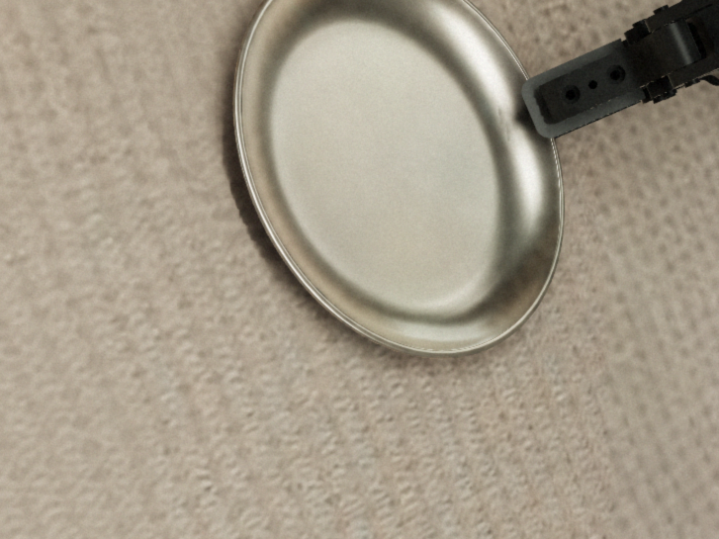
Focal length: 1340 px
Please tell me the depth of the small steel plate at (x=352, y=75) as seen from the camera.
44.9 cm
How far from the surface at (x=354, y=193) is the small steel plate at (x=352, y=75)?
4.2 cm
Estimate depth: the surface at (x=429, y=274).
44.8 cm
